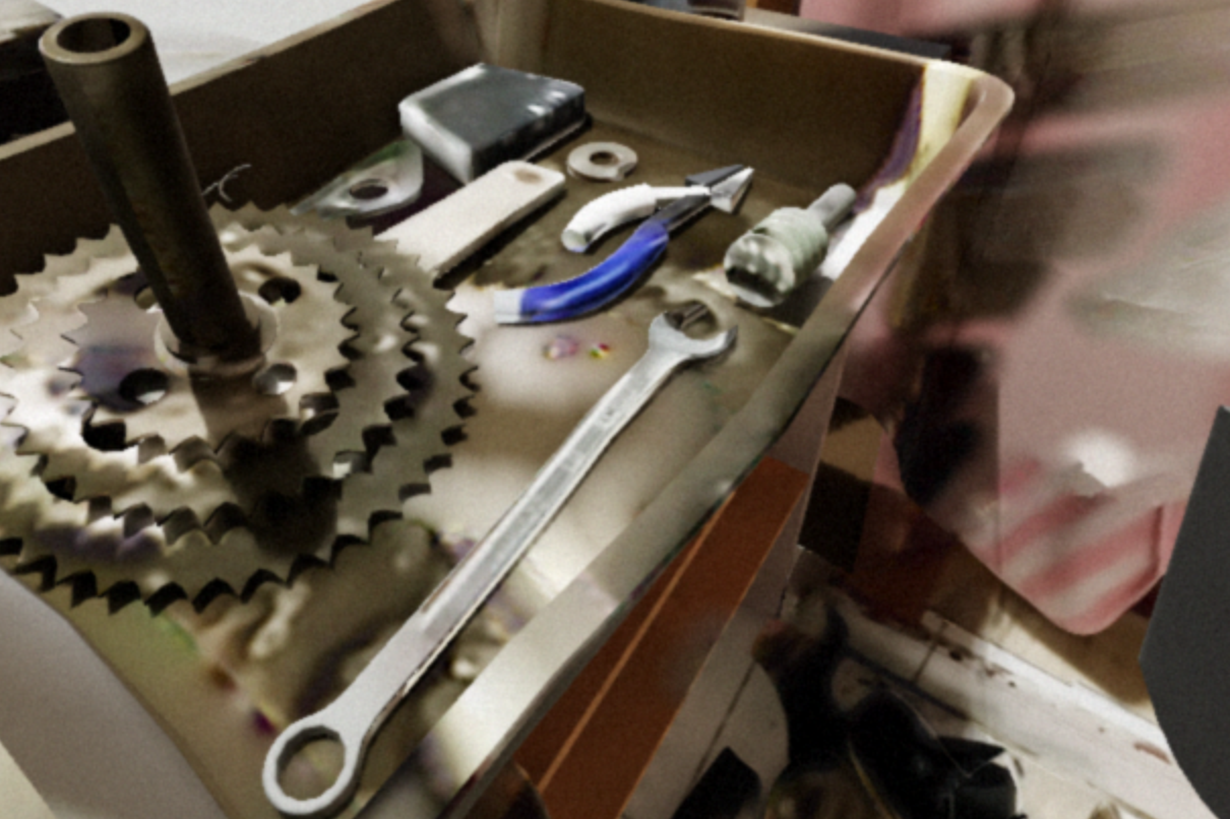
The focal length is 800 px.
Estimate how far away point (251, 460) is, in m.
0.246
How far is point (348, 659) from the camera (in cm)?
21.5
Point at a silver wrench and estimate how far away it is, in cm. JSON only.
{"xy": [590, 439], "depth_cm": 26.7}
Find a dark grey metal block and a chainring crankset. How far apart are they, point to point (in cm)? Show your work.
Dark grey metal block: pixel (472, 114), depth ≈ 41.9 cm
Chainring crankset: pixel (232, 486), depth ≈ 23.9 cm
Gap across the image ≈ 16.0 cm
Depth gap = 41.9 − 23.9 = 18.0 cm
Straight-line distance = √(gap across the image² + depth gap²) = √(16.0² + 18.0²) = 24.1 cm
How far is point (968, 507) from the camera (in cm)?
86.4
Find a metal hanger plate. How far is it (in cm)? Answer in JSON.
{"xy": [403, 187], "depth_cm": 39.9}
